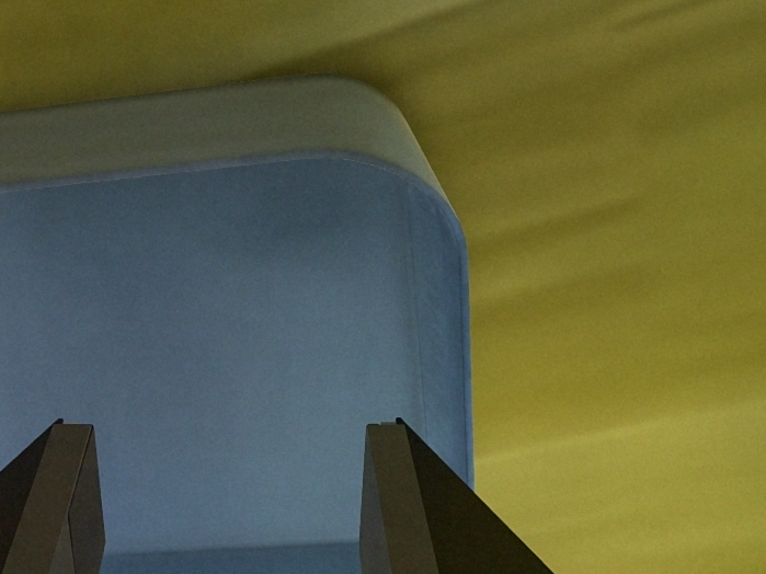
the surface at (239, 198) relative offset (hand frame) = 0.0 inches right / 0.9 inches up / 2.6 inches forward
the surface at (426, 422) forward offset from the gripper tips along the tool axis = 3.0 inches
forward end effector travel left to the surface at (65, 375) = 3.2 inches
the surface at (426, 422) L/R of the fingertips = right
the surface at (65, 375) left or right of hand = left
